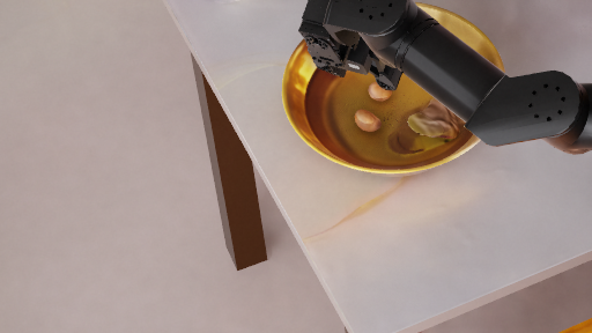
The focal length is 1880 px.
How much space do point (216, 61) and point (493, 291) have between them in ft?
1.88

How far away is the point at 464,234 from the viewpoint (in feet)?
8.38

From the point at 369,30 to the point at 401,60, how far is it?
0.193 feet

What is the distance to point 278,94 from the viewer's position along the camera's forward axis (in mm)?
2731

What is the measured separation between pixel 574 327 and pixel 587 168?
31.5 cm

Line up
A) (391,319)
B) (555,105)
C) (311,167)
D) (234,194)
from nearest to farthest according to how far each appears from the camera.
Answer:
(555,105), (391,319), (311,167), (234,194)

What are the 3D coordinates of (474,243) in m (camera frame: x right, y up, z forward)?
(0.242, -0.104, 2.543)

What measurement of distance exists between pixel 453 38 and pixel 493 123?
15.2 centimetres

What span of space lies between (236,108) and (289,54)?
0.12 meters

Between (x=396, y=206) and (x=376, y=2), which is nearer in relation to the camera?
(x=376, y=2)

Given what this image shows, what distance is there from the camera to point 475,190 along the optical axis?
2598 mm

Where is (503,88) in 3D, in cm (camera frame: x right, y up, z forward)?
(23.7, 8.9, 214.4)

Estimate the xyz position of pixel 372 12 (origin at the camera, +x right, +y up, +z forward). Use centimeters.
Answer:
(9.1, 18.3, 223.2)

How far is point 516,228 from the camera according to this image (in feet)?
8.38

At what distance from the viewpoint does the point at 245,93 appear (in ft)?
8.98

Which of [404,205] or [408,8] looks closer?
[408,8]

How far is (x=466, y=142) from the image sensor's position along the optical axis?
2.58 meters

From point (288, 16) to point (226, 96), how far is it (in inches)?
6.92

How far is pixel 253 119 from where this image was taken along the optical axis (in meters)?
2.71

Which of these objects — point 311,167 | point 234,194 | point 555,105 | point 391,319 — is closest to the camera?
point 555,105

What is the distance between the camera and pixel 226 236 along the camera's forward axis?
3447mm

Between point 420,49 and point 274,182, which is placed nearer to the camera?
point 420,49

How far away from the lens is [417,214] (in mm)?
2580
